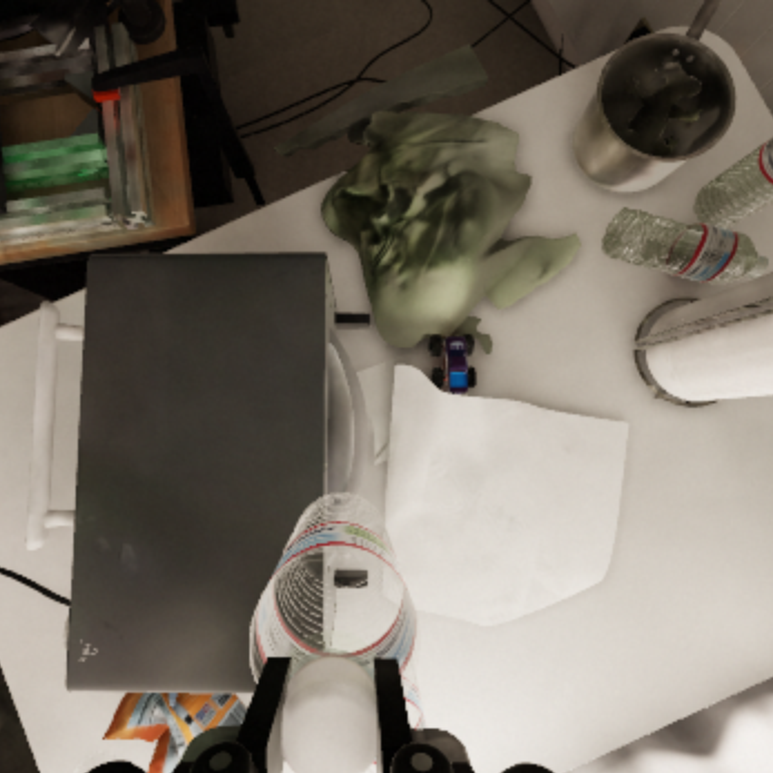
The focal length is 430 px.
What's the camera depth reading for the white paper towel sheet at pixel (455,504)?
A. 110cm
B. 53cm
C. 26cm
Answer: B. 53cm
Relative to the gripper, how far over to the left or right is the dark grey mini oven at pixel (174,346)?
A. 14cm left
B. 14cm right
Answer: A. 14cm left
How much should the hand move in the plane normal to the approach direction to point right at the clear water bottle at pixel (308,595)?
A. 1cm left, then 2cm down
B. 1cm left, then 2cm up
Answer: B. 1cm left, then 2cm up
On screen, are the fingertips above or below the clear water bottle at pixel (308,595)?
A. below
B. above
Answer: A. below
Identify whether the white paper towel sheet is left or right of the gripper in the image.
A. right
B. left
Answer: A. right
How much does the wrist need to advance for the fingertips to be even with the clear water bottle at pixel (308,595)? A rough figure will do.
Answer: 1cm
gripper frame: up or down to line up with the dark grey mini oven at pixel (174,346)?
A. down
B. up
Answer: B. up
